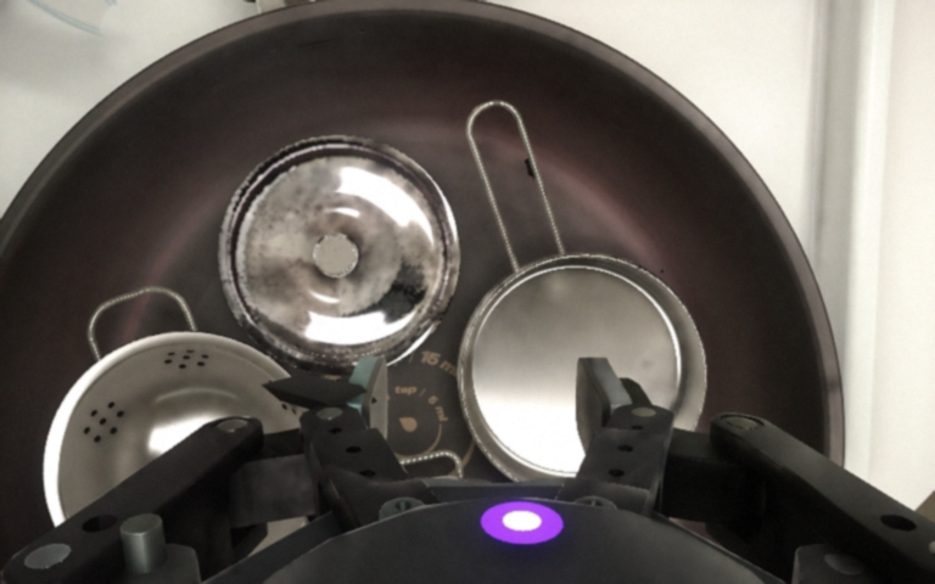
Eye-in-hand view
- tool tip to the domed lid, in tool frame
A: left 0.066 m, up 0.015 m, forward 0.103 m
B: right 0.066 m, up 0.015 m, forward 0.103 m
- A
- tool tip to the point at (892, 61), in tool frame
A: left 0.180 m, down 0.094 m, forward 0.152 m
B: right 0.180 m, up 0.094 m, forward 0.152 m
C: left 0.180 m, up 0.094 m, forward 0.152 m
D: right 0.180 m, down 0.094 m, forward 0.152 m
- B
- Need the left-right offset of the small steel pan seen at (519, 348) wrt the fingertips. Measure in metres.
- Right 0.017 m.
- Is the point at (207, 301) positioned to the left or right of the gripper in this frame?
A: right
B: left
- B
- What is the current distance between the fingertips and the point at (362, 312)?
A: 0.109 m
B: 0.054 m
- A
- How far is the small steel pan seen at (519, 348) beyond where the jaws currently end, along the gripper axis?
A: 0.066 m
B: 0.110 m
C: 0.184 m
- B
